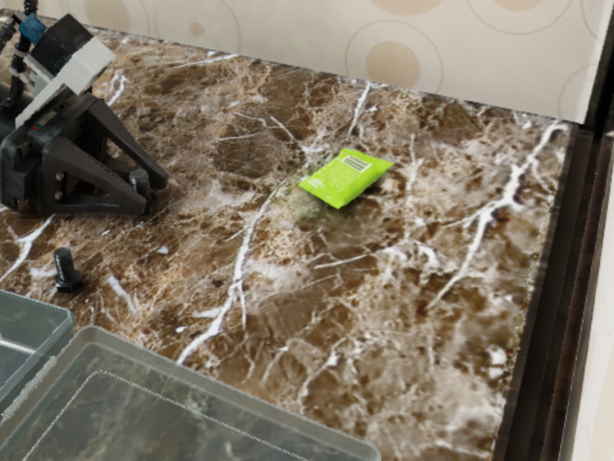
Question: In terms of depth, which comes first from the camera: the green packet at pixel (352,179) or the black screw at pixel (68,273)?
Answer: The black screw.

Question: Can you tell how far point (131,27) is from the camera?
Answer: About 98.0 centimetres.

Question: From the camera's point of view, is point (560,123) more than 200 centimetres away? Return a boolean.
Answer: False

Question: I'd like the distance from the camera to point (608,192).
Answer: About 75.3 centimetres.

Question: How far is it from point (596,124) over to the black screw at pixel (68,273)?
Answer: About 51.2 centimetres.

